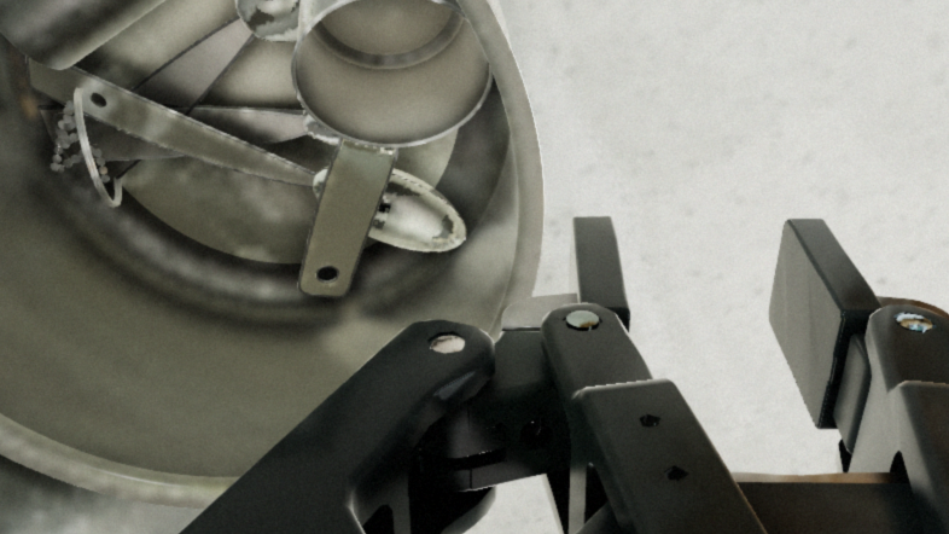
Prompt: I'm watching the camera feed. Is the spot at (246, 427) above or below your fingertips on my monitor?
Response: The spot at (246, 427) appears below the fingertips in the picture.

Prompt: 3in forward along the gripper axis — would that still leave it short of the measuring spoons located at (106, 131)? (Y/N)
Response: Y

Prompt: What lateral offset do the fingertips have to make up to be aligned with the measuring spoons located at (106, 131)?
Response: Best guess: 6.5in to the left.

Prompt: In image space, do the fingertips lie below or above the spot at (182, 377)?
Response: The fingertips appear above the spot at (182, 377) in the photo.

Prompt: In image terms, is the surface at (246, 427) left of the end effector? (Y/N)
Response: Y

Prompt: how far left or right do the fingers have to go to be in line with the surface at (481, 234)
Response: Just about 1.8in to the left.

